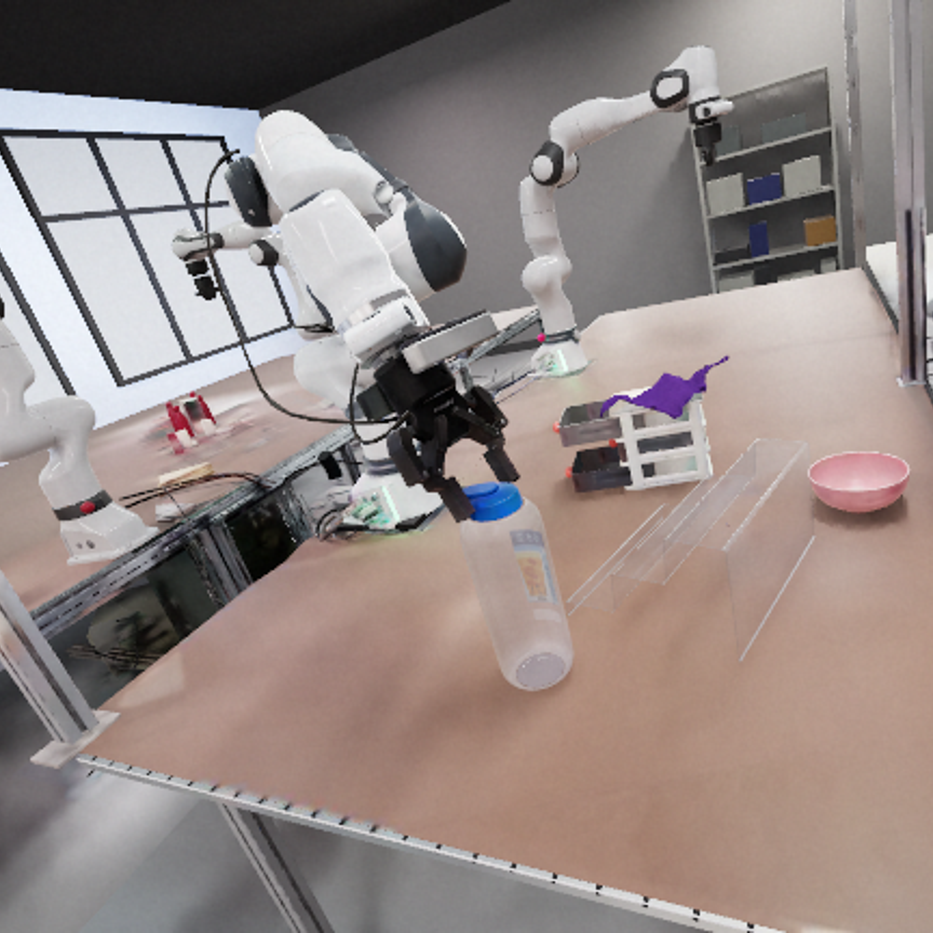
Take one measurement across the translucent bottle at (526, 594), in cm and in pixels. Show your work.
Physical size ≈ 9.0 cm
Opposite edges: (481, 609), (557, 585)
Size in pixels = sqrt((557 - 481)^2 + (609 - 585)^2) = 80 px
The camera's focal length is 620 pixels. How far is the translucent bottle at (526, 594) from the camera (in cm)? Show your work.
Depth = focal length * physical size / size in pixels = 620 * 9.0 / 80 = 69.8 cm
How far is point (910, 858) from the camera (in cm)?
46.8
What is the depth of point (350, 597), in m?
1.052
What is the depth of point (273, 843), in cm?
98.2
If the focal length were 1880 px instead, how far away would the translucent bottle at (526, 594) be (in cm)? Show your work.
Depth = focal length * physical size / size in pixels = 1880 * 9.0 / 80 = 211.5 cm
